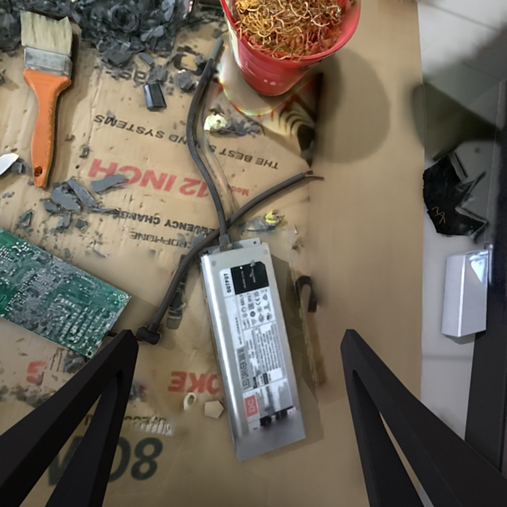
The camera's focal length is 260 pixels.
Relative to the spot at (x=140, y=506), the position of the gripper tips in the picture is higher.
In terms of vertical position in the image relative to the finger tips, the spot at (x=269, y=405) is further down.
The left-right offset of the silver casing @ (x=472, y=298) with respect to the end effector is 32.2 cm right.
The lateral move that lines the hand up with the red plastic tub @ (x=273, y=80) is 3.1 cm right.
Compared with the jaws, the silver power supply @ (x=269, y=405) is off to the right.
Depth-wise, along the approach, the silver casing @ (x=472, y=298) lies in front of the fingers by 18.6 cm.
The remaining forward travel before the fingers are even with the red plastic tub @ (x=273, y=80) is 32.4 cm.
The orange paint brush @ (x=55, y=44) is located 40.0 cm from the end effector's fingertips.
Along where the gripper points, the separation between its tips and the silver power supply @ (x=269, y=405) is 5.0 cm.
